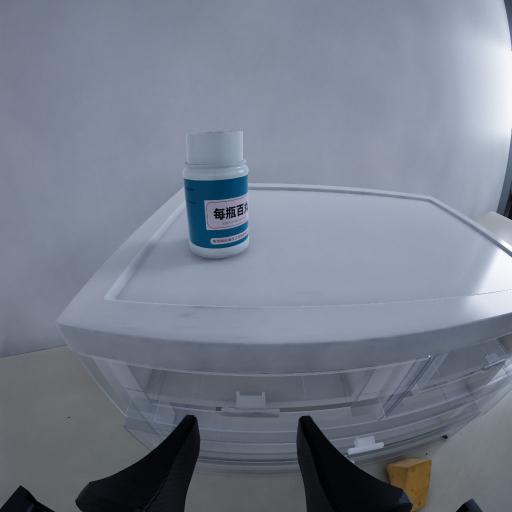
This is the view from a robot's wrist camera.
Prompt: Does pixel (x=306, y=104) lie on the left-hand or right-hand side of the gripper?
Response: Looks like right.

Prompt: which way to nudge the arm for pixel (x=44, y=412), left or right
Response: Pixel (x=44, y=412)? left.

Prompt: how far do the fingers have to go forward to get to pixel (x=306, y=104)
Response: I'd say 10.7 inches.

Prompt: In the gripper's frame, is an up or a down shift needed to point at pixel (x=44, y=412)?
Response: Move the gripper down.

